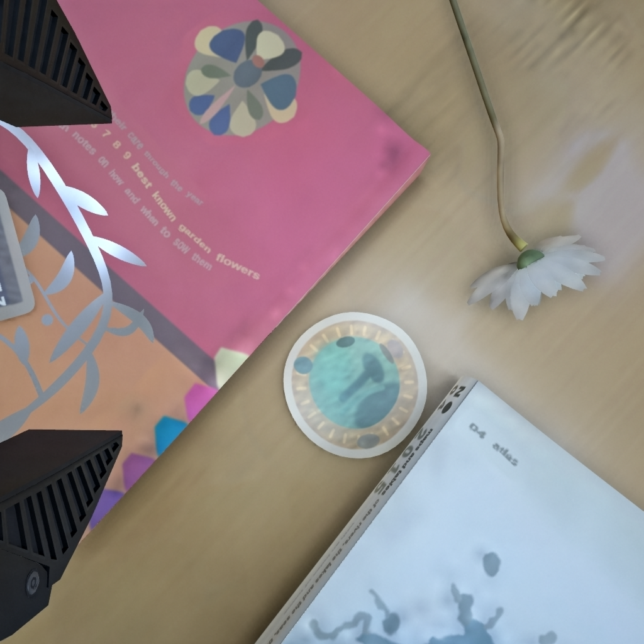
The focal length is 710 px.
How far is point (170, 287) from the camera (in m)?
0.29
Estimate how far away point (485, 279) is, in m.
0.31
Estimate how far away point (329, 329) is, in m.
0.31
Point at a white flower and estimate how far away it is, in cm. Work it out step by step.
Pixel: (553, 253)
Edge pixels: (489, 300), (595, 250)
Apparent span = sqrt((595 - 489)**2 + (300 - 250)**2) = 117 px
True span ~ 5.0 cm
Depth = focal length * true span / apparent span = 710 * 5.0 / 117 = 30.3 cm
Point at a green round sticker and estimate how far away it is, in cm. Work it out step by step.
Pixel: (363, 390)
Edge pixels: (304, 332), (407, 435)
Apparent span = sqrt((407 - 304)**2 + (435 - 332)**2) = 146 px
True span ~ 6.4 cm
Depth = focal length * true span / apparent span = 710 * 6.4 / 146 = 31.1 cm
